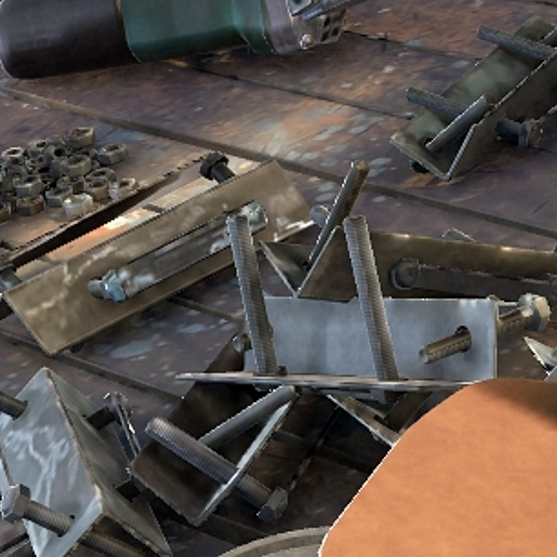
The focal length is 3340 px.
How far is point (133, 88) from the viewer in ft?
5.745

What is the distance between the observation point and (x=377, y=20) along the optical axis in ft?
5.772

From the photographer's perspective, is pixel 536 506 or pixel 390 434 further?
pixel 390 434

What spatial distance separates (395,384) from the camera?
1.211 m

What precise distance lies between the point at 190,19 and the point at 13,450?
449 mm

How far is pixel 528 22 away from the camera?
1.638m

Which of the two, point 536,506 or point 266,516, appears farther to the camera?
point 266,516

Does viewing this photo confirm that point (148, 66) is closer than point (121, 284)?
No

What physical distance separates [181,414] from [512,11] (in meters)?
0.491

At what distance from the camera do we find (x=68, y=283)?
145.5 centimetres

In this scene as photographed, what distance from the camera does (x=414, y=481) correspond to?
1110 millimetres

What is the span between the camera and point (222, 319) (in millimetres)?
1450

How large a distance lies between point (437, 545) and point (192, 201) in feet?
1.445

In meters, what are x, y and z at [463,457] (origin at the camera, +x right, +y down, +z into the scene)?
(0.062, 0.060, 1.124)

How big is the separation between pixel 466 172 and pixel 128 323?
7.13 inches

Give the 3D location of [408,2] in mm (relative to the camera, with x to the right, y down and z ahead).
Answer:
(69, -146, 1774)

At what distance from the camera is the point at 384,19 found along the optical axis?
1.759 m
